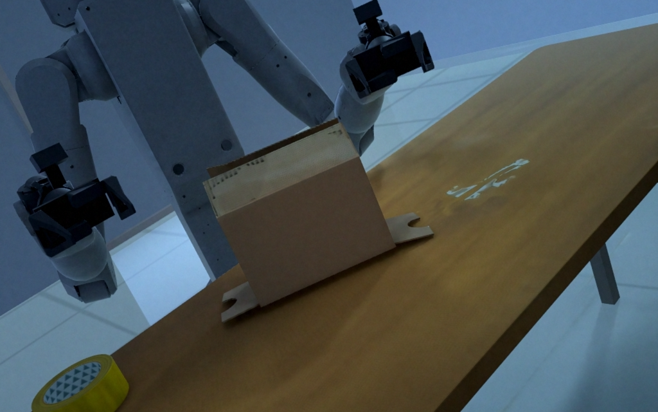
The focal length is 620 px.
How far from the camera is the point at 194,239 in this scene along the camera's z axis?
1496 millimetres

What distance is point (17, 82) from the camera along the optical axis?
1.291m

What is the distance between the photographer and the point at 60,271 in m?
1.213

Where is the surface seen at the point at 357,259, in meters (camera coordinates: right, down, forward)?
(0.039, 0.073, 0.846)

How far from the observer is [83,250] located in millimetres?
1149

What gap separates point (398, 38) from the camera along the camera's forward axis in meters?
1.029

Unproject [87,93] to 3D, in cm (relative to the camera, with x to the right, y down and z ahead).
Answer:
(-53.0, -24.6, 135.6)

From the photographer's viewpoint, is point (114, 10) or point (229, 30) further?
point (229, 30)

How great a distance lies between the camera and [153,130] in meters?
1.327

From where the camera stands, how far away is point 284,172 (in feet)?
2.658

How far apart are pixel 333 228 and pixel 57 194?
0.424 meters

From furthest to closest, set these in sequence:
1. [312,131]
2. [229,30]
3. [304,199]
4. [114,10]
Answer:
[229,30]
[114,10]
[312,131]
[304,199]

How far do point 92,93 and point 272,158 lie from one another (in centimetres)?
72.0

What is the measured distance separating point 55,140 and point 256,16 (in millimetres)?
532

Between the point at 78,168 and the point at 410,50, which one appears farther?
the point at 78,168

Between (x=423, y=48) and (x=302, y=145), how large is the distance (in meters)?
0.327

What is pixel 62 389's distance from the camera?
31.92 inches
